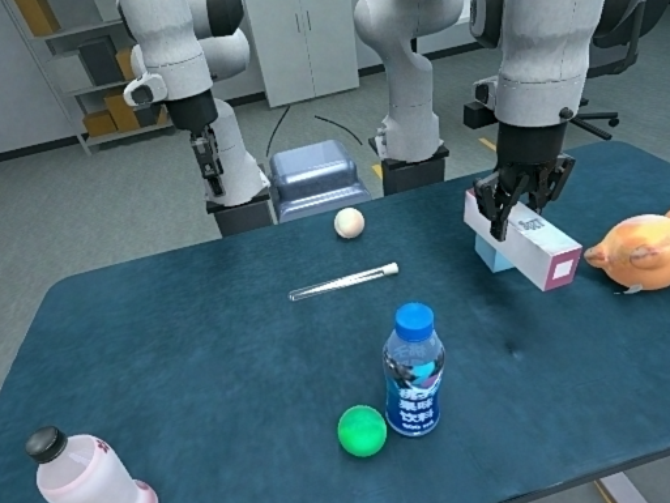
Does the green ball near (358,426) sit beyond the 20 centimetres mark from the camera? Yes.
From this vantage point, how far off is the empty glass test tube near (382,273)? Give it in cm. 77.6 centimetres.
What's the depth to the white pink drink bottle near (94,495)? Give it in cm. 38.0 centimetres.
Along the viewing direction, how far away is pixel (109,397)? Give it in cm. 64.4 centimetres.
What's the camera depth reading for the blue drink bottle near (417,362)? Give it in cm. 42.3 centimetres.
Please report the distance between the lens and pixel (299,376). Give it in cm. 62.5 centimetres.
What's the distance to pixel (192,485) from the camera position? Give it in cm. 50.7 centimetres.
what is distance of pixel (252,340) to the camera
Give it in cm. 70.3 centimetres.
